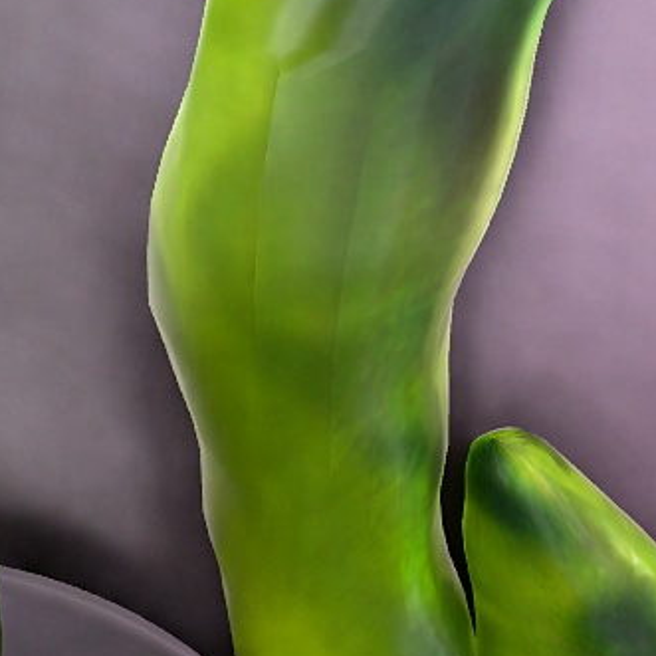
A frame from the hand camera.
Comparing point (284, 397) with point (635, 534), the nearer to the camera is point (284, 397).
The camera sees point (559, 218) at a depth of 140mm.
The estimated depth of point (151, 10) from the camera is 130mm.
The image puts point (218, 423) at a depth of 121mm.
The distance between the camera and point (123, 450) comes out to 173mm.
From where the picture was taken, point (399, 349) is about 121mm away.
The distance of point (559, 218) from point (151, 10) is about 53mm.
